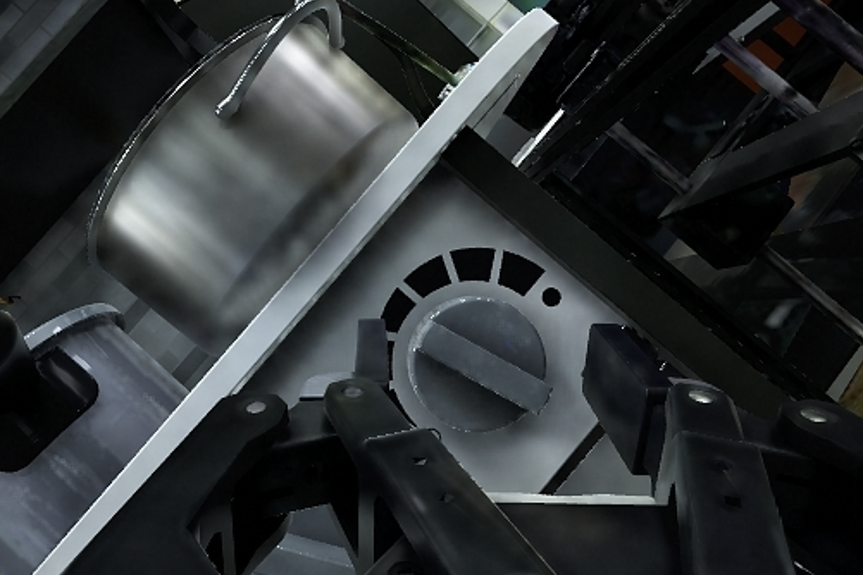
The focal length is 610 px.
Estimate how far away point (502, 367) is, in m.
0.167
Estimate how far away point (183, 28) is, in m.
0.381
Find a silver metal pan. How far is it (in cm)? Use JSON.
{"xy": [207, 216], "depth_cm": 17.0}
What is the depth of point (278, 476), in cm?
11.4
